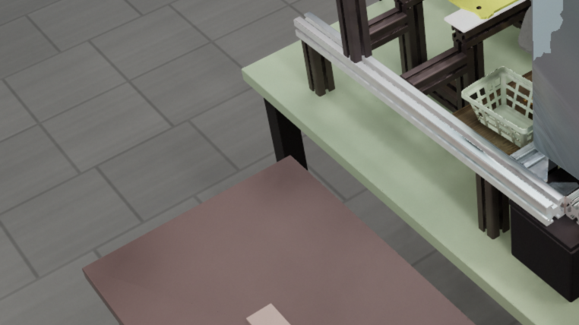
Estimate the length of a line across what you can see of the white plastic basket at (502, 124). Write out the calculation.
Physical size: about 10.3 cm
Edges: (489, 128), (522, 76)
Apparent size = sqrt((522 - 489)^2 + (128 - 76)^2) = 62 px
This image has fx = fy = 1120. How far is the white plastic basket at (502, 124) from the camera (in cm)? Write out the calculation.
Distance = focal length * physical size / apparent size = 1120 * 10.3 / 62 = 186.1 cm
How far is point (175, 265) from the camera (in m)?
1.874
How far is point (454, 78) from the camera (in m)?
1.988
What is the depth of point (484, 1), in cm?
199.0
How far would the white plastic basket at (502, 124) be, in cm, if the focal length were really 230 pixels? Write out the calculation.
Distance = focal length * physical size / apparent size = 230 * 10.3 / 62 = 38.2 cm
